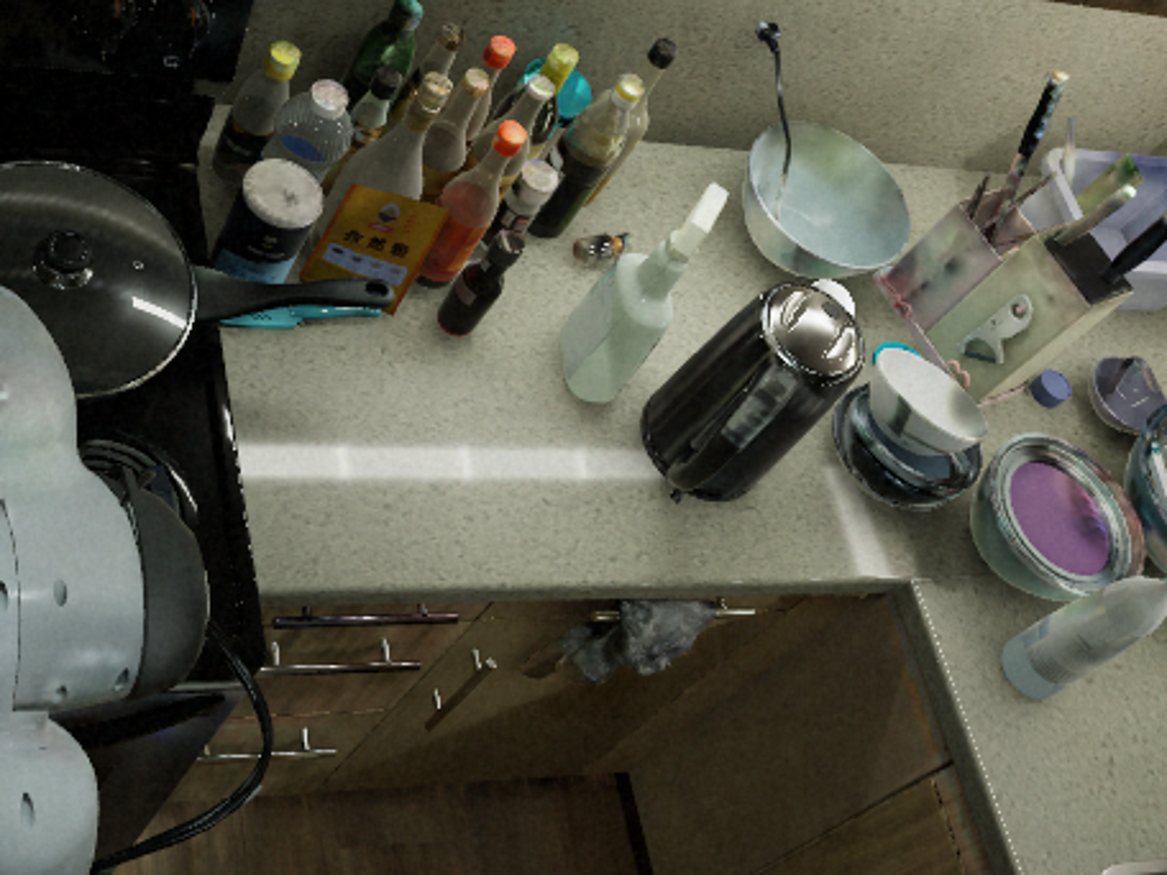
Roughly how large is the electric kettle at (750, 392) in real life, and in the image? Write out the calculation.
Physical size ~ 26.9 cm
Opposite edges: (668, 475), (849, 294)
Size in the image = sqrt((849 - 668)**2 + (475 - 294)**2) = 256 px
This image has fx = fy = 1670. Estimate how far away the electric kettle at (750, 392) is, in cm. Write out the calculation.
Depth = focal length * physical size / size in the image = 1670 * 26.9 / 256 = 175.5 cm
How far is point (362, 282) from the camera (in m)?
1.654
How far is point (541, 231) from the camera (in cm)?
196.3
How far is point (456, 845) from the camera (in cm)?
243.7
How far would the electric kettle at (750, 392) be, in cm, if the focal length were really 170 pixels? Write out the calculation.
Depth = focal length * physical size / size in the image = 170 * 26.9 / 256 = 17.9 cm
